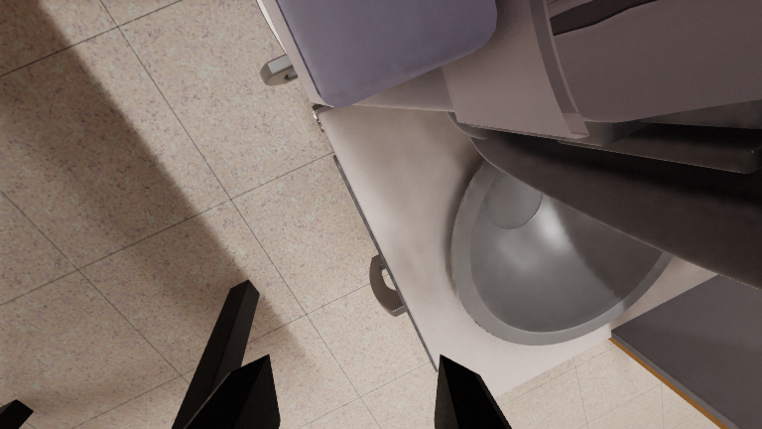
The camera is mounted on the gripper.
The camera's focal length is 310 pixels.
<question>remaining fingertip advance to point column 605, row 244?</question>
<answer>15.5 centimeters</answer>
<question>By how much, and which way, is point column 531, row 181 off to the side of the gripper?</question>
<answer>5.5 centimeters to the right</answer>
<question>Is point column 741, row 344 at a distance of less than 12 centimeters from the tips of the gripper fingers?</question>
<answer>Nope</answer>
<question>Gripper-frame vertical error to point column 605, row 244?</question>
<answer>3.7 centimeters down</answer>
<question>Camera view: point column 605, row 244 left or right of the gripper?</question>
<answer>Right</answer>
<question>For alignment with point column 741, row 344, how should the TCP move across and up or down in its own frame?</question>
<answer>25.0 centimeters to the right and 8.5 centimeters down</answer>
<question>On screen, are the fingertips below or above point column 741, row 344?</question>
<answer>Below</answer>
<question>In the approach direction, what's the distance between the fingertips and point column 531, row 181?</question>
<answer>3.7 centimeters</answer>
